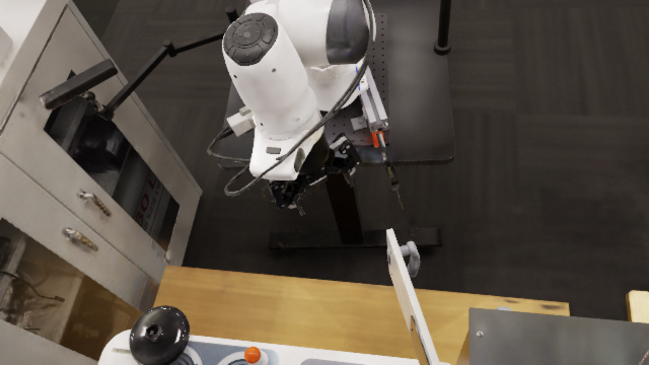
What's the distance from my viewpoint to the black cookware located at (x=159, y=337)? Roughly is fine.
1.0 m
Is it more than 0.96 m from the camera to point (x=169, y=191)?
yes
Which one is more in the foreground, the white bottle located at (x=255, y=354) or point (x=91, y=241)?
the white bottle located at (x=255, y=354)
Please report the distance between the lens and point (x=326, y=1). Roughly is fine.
0.7 m
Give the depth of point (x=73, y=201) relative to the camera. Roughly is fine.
1.4 m
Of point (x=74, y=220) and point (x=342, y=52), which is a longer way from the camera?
point (x=74, y=220)
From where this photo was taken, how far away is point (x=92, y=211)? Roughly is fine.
1.5 m
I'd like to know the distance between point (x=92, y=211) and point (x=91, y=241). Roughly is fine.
0.1 m
